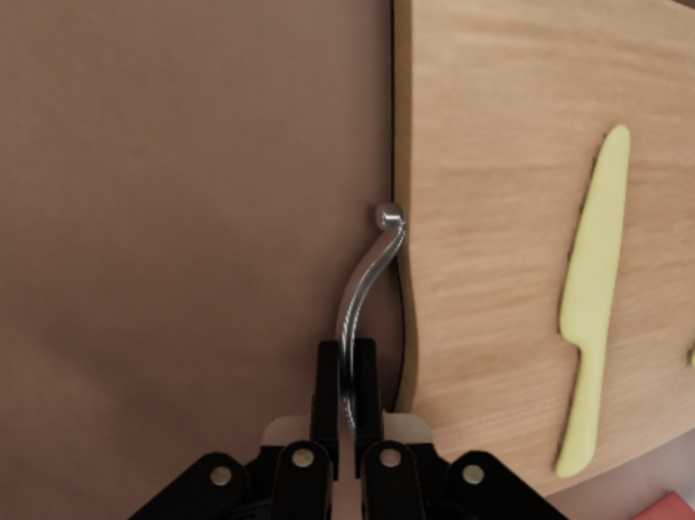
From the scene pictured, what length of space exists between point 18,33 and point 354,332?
0.123 metres

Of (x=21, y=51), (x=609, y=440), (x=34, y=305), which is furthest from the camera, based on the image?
(x=609, y=440)

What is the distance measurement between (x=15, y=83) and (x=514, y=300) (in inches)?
6.00

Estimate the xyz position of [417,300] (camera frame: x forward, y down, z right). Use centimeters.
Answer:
(12.2, 1.1, 1.9)

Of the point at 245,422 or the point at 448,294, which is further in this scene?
the point at 245,422

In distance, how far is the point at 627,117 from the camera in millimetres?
108

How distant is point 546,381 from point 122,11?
0.179 m

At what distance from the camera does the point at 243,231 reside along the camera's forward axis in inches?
4.67

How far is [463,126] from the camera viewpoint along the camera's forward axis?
3.96 inches

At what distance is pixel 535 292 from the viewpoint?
0.130 m

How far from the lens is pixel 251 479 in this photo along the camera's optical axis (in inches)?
3.70

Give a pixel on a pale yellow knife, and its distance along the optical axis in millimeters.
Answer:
(578, 328), 138 millimeters

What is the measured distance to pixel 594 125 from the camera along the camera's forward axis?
0.107 metres

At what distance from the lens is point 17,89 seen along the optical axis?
86mm

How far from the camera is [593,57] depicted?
9.8cm

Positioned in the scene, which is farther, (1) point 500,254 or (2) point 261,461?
(1) point 500,254

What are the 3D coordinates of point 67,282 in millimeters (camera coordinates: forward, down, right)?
(113, 6, -81)

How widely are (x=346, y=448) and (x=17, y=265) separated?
0.138 metres
